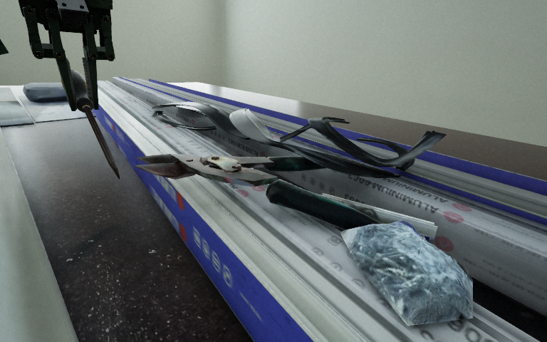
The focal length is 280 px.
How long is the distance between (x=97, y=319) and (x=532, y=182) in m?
0.503

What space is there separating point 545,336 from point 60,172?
0.616 m

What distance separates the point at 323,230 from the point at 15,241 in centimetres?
28.3

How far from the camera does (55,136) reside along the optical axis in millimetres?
628

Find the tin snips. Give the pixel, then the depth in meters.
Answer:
(223,165), 0.267 meters

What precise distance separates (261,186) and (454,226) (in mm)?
200

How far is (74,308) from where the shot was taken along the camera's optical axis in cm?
21.5

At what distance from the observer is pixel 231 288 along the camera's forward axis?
8.30 inches

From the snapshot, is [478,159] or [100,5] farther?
[478,159]

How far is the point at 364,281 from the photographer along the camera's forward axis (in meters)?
0.184

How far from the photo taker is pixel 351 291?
17.9 centimetres

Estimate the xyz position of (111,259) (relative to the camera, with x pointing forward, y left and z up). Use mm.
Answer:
(266, 156, -85)

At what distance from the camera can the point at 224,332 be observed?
0.662 ft

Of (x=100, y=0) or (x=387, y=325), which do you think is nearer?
(x=387, y=325)

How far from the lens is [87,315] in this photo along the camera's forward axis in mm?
209

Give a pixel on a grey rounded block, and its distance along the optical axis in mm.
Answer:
(40,90), 940 mm

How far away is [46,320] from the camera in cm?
18.1

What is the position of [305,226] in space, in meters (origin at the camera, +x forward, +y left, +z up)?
(0.241, -0.028, -0.049)

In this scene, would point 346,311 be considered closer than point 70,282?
Yes
